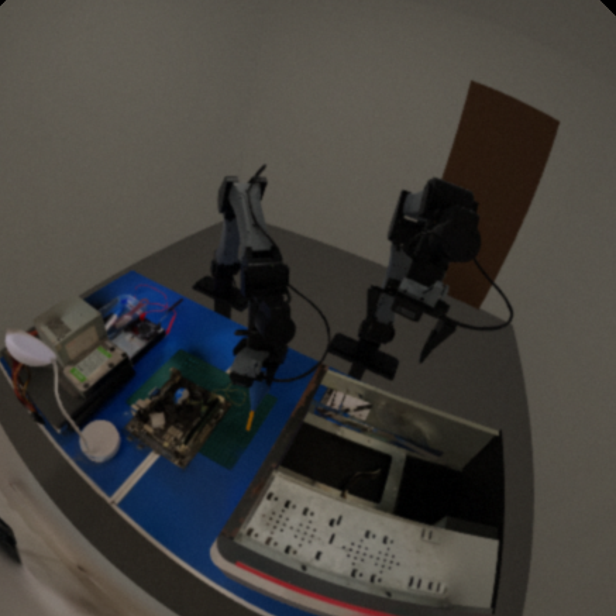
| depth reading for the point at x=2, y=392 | 1072mm |
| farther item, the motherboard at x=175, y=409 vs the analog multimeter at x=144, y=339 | the analog multimeter |
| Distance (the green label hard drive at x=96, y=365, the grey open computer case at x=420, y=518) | 777mm |
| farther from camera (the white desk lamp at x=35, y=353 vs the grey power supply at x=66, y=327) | the grey power supply |
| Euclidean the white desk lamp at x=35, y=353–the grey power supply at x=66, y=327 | 222mm |
